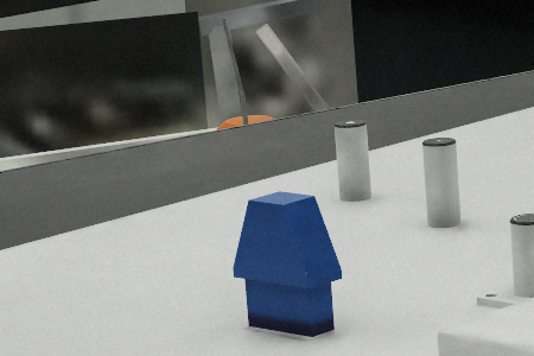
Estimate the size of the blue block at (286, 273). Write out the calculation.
Real size ~ 2.8 cm
Edges: (279, 330), (298, 193)
Size in the image = sqrt((298 - 279)**2 + (330 - 193)**2) = 138 px
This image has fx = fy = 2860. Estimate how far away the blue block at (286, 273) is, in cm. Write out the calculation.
Distance from the camera = focal length * real size / size in the image = 2860 * 2.8 / 138 = 58.0 cm
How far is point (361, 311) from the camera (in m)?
0.578
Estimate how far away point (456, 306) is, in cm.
57.6
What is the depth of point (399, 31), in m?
1.127
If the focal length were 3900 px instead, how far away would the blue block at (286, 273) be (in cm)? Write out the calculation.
Distance from the camera = focal length * real size / size in the image = 3900 * 2.8 / 138 = 79.1 cm
